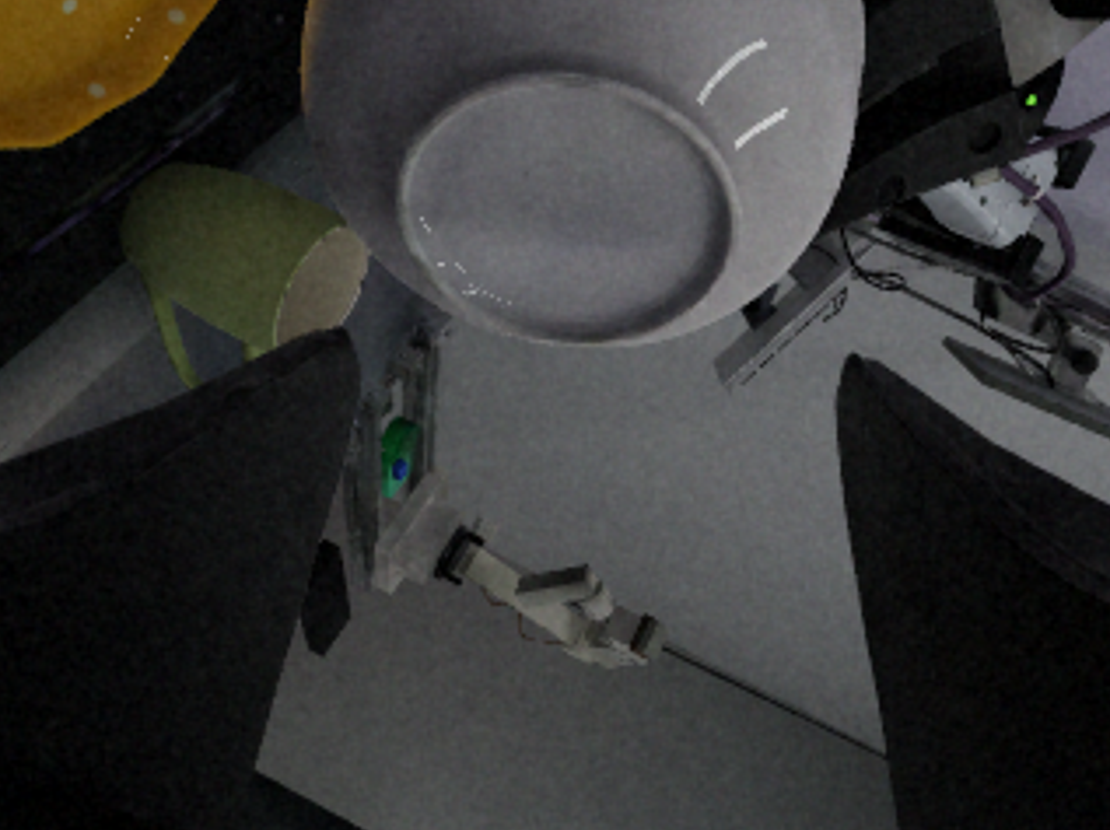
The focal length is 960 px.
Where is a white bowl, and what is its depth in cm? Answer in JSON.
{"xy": [551, 113], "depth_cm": 15.0}
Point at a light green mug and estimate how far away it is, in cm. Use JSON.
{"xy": [285, 281], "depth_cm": 46.6}
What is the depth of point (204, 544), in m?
0.10
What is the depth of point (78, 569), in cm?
7.9
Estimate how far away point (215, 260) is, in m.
0.47
